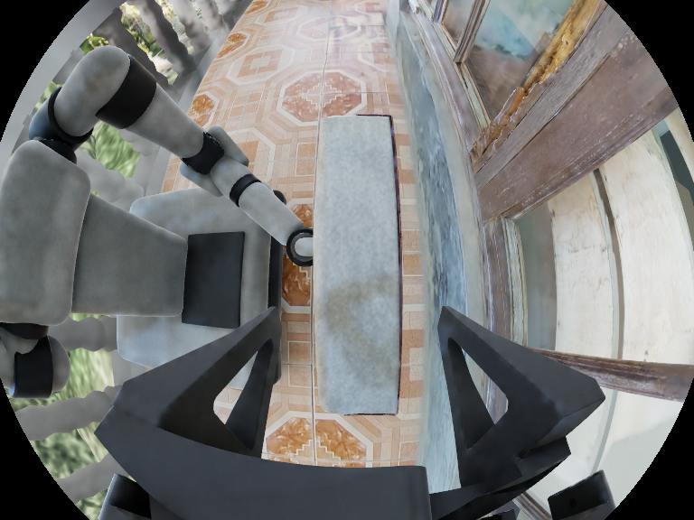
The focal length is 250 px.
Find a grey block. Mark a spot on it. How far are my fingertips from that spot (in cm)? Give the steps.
Where the fingertips would meet: pixel (360, 318), depth ≈ 11.2 cm
Grey block: pixel (347, 351), depth ≈ 12.7 cm
Forward = object depth - fingertip depth = 12.7 - 11.2 = 1.5 cm
Right of the fingertips ≈ -0.6 cm
Down from the fingertips ≈ 2.2 cm
Distance = √(forward² + right² + down²) = √(1.5² + (-0.6)² + 2.2²) = 2.7 cm
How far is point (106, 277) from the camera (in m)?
0.244
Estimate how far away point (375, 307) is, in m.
0.128
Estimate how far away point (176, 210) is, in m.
0.511
